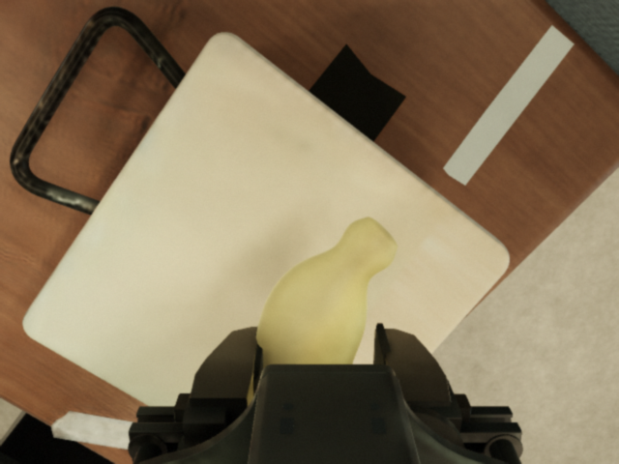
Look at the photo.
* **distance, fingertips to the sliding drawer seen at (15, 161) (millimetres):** 177
